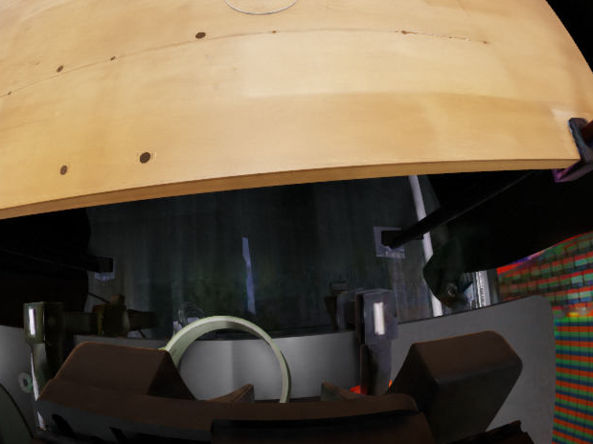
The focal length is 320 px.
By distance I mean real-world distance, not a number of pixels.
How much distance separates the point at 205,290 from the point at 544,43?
42.57 inches

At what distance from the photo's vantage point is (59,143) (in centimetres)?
22.5

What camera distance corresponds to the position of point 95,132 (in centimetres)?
22.8

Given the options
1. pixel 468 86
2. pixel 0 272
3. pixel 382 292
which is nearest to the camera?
pixel 382 292

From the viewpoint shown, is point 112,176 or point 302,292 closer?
point 112,176

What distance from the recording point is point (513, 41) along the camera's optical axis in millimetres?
280

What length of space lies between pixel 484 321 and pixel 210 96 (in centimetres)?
28.3

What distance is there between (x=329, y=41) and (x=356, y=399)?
288 millimetres

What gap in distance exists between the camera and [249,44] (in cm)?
25.4

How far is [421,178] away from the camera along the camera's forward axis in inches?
45.85

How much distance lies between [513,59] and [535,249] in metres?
0.60

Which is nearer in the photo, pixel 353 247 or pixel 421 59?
pixel 421 59

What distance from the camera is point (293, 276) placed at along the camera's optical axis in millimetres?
1057

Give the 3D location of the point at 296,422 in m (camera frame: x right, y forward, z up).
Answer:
(0.000, 0.037, -0.026)

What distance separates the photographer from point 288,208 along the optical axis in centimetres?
111.4

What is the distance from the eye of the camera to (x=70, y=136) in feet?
0.74

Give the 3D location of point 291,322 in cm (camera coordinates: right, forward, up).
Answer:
(-1.5, 101.9, -33.1)
